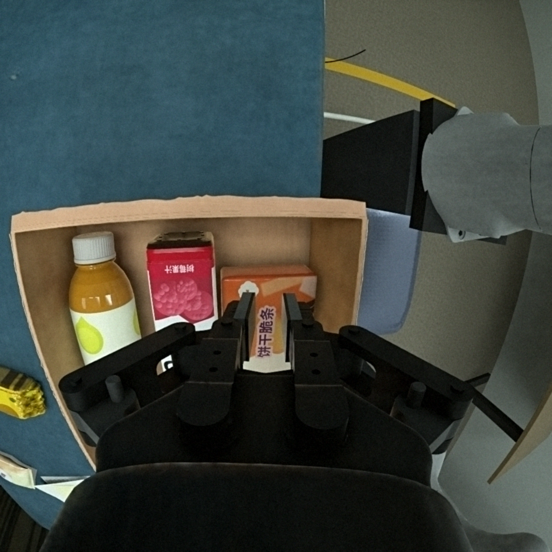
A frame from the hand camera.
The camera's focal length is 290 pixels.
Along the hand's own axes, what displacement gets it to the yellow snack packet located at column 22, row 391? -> Left: 32.7 centimeters / down: 15.2 centimeters / forward: 5.6 centimeters.
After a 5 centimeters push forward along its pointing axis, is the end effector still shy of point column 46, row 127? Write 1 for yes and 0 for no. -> 1
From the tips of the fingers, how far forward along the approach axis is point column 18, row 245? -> Approx. 0.6 centimeters.
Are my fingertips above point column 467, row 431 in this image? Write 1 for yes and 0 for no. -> 1.
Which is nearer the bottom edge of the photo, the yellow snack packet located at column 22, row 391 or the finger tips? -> The yellow snack packet located at column 22, row 391.
